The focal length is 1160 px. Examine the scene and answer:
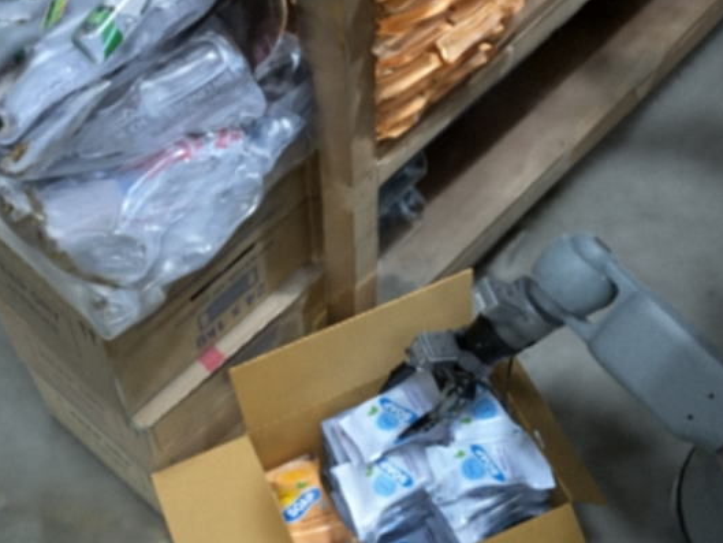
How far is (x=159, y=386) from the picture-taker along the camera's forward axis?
1382 mm

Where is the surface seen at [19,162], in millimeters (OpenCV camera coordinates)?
(-298, -96, 1005)

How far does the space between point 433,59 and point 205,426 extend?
0.554m

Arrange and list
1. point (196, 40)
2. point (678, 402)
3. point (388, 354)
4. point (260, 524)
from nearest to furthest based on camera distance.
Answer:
point (196, 40) → point (678, 402) → point (260, 524) → point (388, 354)

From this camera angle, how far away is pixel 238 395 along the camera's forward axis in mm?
1427

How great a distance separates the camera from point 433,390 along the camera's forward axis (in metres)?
1.496

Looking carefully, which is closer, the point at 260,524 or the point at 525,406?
the point at 260,524

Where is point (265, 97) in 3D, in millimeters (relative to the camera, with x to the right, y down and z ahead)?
(-99, -180, 1207)

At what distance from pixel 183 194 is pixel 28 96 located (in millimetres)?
201

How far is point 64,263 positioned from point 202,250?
13.4 centimetres

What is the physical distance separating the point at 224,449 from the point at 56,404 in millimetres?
342

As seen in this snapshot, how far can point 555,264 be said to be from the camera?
4.321ft

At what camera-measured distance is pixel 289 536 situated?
1398 millimetres

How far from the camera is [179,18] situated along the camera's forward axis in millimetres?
1067

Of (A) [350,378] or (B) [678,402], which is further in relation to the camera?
(A) [350,378]

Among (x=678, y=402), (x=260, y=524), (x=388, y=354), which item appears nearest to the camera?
(x=678, y=402)

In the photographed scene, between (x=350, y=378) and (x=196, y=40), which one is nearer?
(x=196, y=40)

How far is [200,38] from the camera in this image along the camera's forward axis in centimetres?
112.4

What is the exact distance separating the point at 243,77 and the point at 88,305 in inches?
10.80

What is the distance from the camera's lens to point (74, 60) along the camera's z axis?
101.7cm

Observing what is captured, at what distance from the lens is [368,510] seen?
1.456m

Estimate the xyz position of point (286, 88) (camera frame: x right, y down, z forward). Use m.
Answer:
(-0.078, -0.191, 1.214)

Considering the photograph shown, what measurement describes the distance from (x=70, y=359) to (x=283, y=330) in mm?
276
